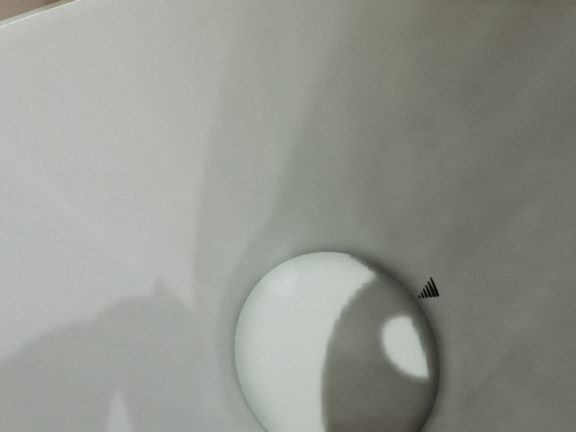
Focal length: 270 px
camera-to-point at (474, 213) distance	6.6 centimetres
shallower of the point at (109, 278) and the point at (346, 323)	the point at (109, 278)
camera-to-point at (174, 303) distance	6.1 centimetres
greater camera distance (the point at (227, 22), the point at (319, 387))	the point at (319, 387)
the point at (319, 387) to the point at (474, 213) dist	6.3 centimetres
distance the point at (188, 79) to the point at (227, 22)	1.4 centimetres
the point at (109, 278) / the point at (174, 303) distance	2.0 centimetres
